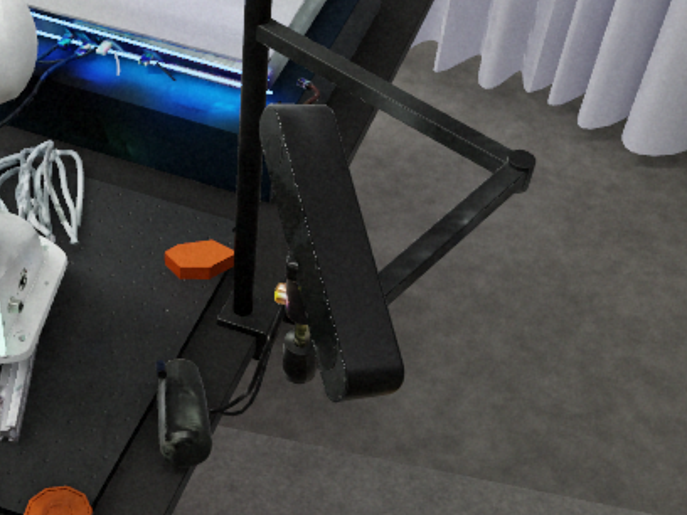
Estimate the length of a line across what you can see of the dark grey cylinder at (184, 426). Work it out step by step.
True size ≈ 11.7 cm
Edge pixels: (178, 358), (188, 467)
Size in pixels = √((188 − 178)² + (467 − 358)²) = 109 px
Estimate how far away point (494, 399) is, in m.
2.144
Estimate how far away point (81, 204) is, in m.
1.291
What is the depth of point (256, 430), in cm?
204.9
